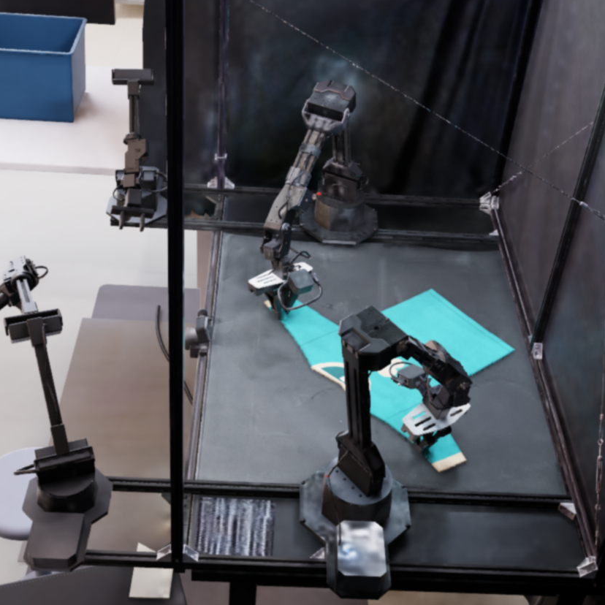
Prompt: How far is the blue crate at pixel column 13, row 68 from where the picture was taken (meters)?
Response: 2.81 m

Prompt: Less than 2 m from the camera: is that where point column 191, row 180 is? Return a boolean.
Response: false

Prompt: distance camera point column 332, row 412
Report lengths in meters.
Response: 2.03 m

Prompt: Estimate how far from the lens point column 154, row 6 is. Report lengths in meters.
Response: 2.38 m

